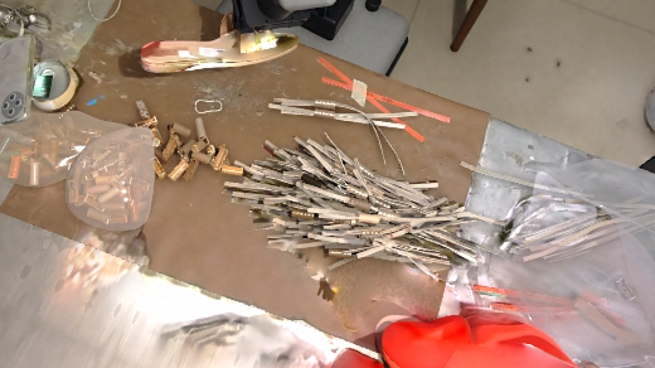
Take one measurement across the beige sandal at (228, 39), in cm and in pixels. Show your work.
Real span ≈ 24.2 cm
Edges: (142, 47), (294, 34)
Span in pixels = √((294 − 142)² + (47 − 34)²) = 153 px
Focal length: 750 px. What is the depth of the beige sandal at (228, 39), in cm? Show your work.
Depth = focal length × real span ÷ span in pixels = 750 × 24.2 ÷ 153 = 118.6 cm
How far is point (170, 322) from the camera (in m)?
1.107
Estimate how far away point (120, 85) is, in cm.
125.5
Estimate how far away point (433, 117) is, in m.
1.286
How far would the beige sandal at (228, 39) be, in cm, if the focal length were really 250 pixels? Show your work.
Depth = focal length × real span ÷ span in pixels = 250 × 24.2 ÷ 153 = 39.5 cm
